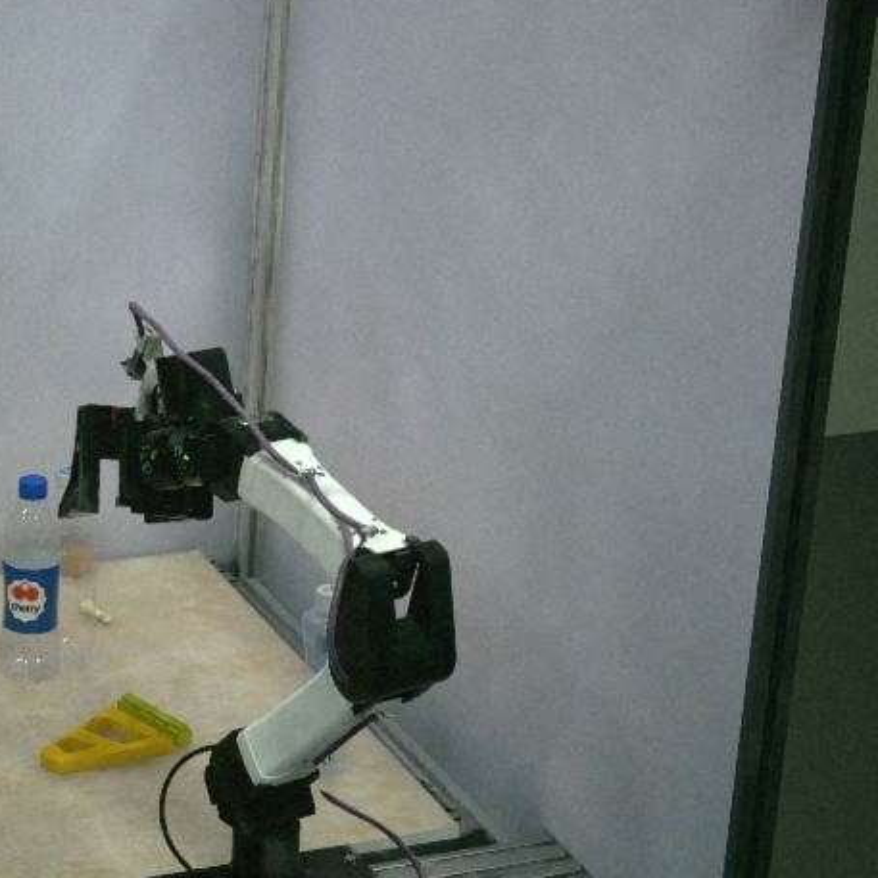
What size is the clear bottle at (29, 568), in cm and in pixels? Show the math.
True size ≈ 21.0 cm
Edge pixels: (29, 496), (29, 685)
Apparent size = 685 - 496 = 189 px
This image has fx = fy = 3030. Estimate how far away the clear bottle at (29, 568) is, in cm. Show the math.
Depth = focal length × true size / apparent size = 3030 × 21.0 / 189 = 336.7 cm
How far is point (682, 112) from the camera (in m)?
2.588
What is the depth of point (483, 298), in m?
2.972
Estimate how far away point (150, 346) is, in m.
2.817
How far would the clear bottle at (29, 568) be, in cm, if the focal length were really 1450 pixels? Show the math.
Depth = focal length × true size / apparent size = 1450 × 21.0 / 189 = 161.1 cm
